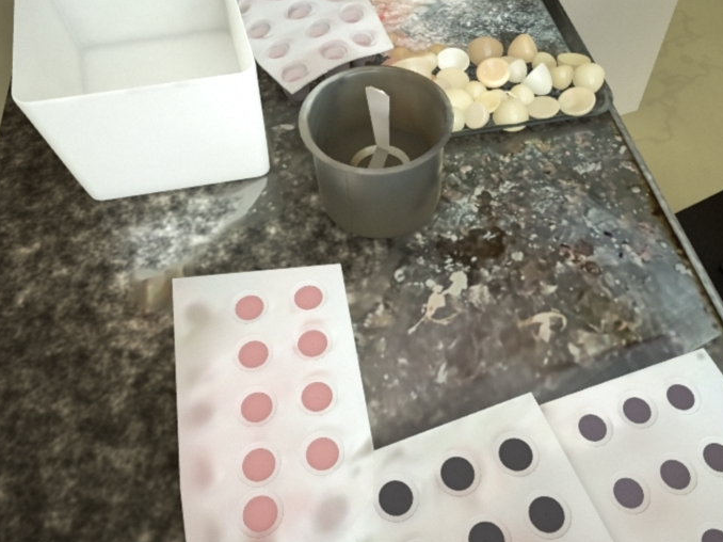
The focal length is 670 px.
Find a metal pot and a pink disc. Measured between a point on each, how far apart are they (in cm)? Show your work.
Metal pot: at (374, 195), depth ≈ 73.2 cm
Pink disc: at (272, 407), depth ≈ 64.5 cm
Offset across the image ≈ 23.3 cm
Depth offset = 73.2 − 64.5 = 8.7 cm
Distance = √(offset across the image² + depth offset²) = √(23.3² + 8.7²) = 24.9 cm
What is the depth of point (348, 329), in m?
0.69
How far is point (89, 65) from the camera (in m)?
1.00
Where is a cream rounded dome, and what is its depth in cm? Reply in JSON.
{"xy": [550, 109], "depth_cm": 89.6}
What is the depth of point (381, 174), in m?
0.69
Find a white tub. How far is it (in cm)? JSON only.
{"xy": [144, 75], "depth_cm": 98.5}
